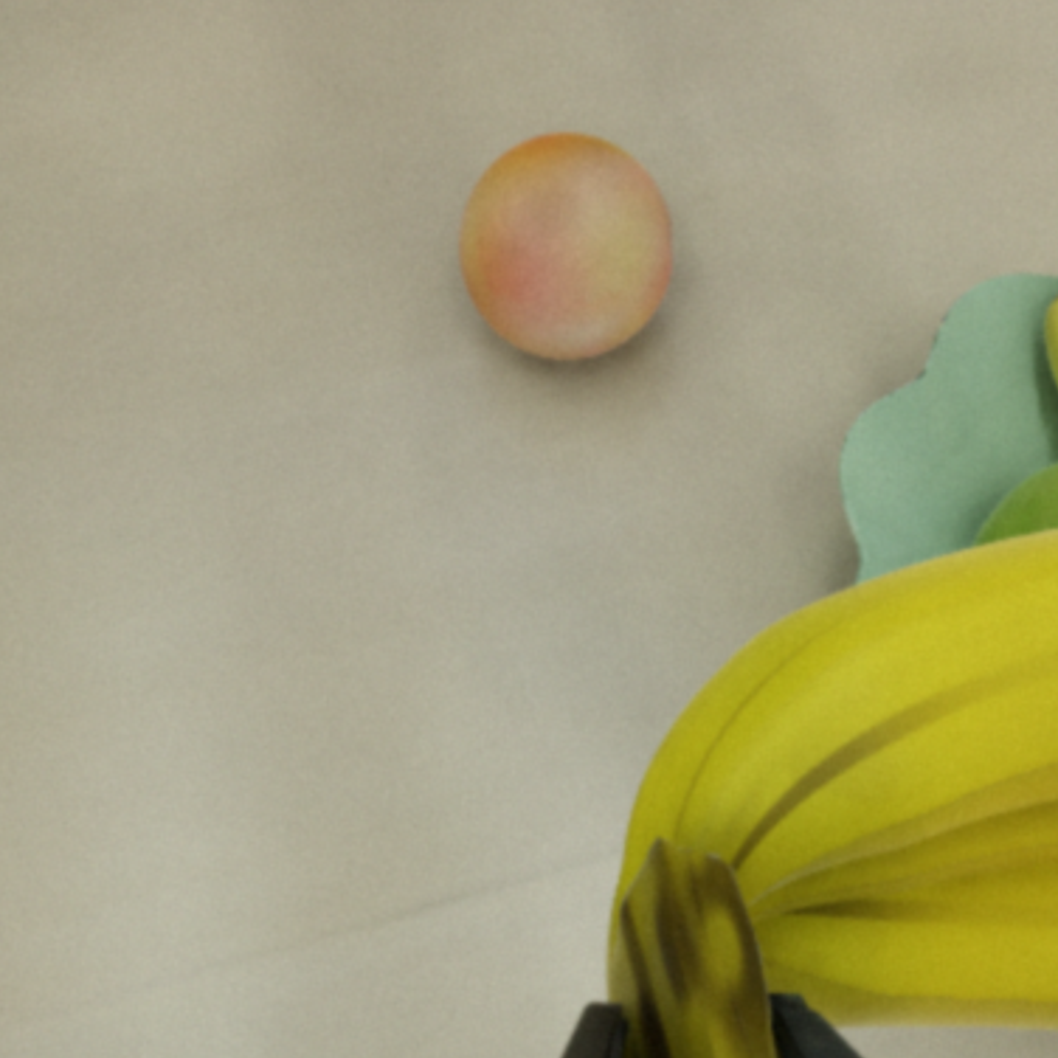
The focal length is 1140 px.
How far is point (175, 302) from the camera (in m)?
0.45
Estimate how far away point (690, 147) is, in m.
0.47
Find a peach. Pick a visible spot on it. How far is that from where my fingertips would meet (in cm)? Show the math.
Where the fingertips would meet: at (694, 976), depth ≈ 12.2 cm
Peach: at (609, 265), depth ≈ 37.9 cm
Ahead = object depth - fingertip depth = 37.9 - 12.2 = 25.7 cm
Right of the fingertips ≈ -0.3 cm
Down from the fingertips ≈ -15.8 cm
Straight-line distance = √(ahead² + right² + down²) = √(25.7² + (-0.3)² + (-15.8)²) = 30.2 cm
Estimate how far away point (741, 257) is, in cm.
45.3
